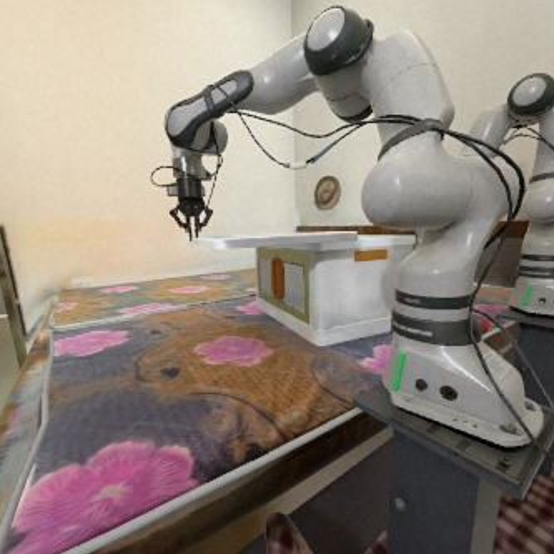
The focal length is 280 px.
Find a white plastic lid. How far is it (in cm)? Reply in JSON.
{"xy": [227, 245], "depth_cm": 56.4}
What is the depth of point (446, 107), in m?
0.417
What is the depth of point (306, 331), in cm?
82.1
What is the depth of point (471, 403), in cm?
39.9
